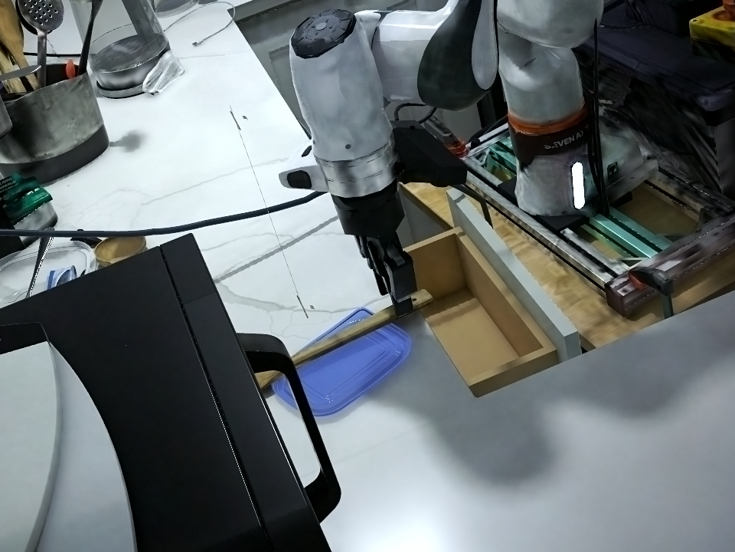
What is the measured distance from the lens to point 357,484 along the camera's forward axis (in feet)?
3.553

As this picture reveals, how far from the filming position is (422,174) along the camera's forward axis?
113.8cm

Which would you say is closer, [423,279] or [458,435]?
[458,435]

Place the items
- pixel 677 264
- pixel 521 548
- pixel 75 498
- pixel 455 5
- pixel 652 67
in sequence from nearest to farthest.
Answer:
pixel 75 498 < pixel 521 548 < pixel 455 5 < pixel 677 264 < pixel 652 67

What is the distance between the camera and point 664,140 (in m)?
1.629

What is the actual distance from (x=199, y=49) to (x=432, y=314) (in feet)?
2.707

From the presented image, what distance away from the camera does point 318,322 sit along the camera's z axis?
4.293 feet

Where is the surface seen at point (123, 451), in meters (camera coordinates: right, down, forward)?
(-0.161, 0.116, 0.703)

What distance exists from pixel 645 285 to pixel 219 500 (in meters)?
0.926

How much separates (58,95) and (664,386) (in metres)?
1.094

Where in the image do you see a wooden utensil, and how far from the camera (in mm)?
(383,316), 1258 mm

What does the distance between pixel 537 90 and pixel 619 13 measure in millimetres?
320

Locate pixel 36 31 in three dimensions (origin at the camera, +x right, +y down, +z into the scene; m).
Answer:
(-0.557, -0.411, 1.789)

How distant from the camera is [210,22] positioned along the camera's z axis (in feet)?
7.131

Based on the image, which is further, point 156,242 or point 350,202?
point 156,242

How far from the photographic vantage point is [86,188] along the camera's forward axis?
173.2 centimetres

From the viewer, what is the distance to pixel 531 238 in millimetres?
1638

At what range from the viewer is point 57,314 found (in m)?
0.853
